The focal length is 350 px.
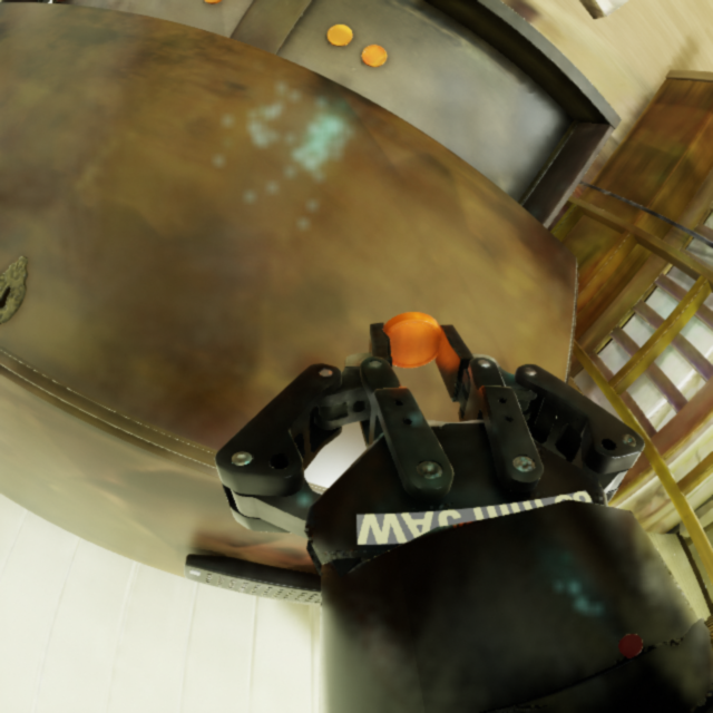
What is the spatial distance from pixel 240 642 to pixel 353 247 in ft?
1.543

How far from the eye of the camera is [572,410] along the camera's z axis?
0.351ft

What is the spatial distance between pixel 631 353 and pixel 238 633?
992 mm

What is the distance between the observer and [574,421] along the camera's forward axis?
10.7 centimetres

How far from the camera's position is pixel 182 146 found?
0.205 meters

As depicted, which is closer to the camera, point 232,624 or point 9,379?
point 9,379

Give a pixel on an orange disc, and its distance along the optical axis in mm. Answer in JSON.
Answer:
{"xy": [421, 330], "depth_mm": 165}

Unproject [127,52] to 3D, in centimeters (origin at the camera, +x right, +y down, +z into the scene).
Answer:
(-20.6, -27.3, 18.4)

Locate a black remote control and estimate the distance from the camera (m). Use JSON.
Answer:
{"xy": [228, 578], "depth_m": 0.268}

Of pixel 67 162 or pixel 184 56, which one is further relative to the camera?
pixel 184 56

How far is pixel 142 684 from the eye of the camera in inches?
8.60

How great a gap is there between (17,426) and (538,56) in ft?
2.125

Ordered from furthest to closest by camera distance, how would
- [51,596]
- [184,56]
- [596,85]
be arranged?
[596,85] → [51,596] → [184,56]

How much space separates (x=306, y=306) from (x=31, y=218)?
21.5cm

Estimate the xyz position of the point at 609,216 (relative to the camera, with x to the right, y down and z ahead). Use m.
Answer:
(0.754, -0.416, 0.803)

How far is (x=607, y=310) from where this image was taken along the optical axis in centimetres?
81.5

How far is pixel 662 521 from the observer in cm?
109.5

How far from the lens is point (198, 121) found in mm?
210

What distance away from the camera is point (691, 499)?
3.354 feet
